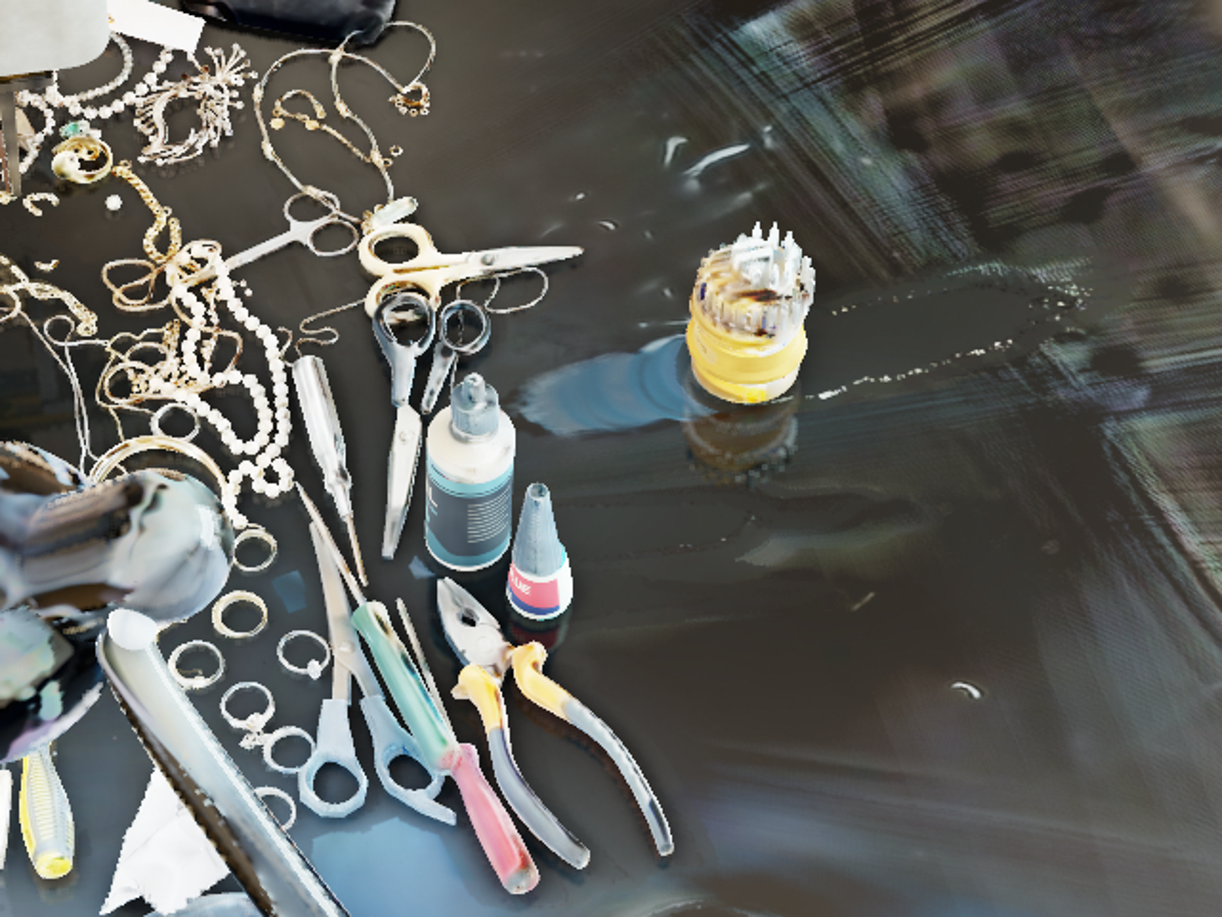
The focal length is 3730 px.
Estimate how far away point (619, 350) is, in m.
1.800
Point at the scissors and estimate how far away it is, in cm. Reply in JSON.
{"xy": [400, 480], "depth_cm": 174.2}
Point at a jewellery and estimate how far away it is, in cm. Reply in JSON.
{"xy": [201, 136], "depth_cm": 186.5}
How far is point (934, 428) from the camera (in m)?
1.777
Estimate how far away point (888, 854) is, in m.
1.634
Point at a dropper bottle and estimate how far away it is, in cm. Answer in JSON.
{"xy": [485, 509], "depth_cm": 168.1}
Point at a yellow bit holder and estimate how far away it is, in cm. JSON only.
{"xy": [739, 295], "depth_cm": 172.9}
